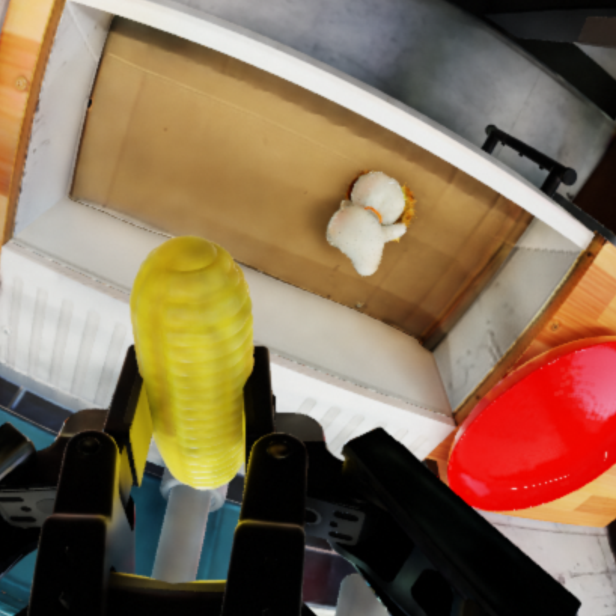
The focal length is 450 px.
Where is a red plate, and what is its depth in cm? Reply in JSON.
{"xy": [594, 416], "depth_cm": 26.0}
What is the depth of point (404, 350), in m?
0.339
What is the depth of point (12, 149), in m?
0.218
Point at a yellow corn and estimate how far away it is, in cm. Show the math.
Pixel: (205, 442)
Endpoints: (137, 362), (252, 362)
Apparent size = 252 − 137 = 115 px
Real size ≈ 2.9 cm
Depth = focal length × real size ÷ apparent size = 450 × 2.9 ÷ 115 = 11.3 cm
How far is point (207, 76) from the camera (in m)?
0.273
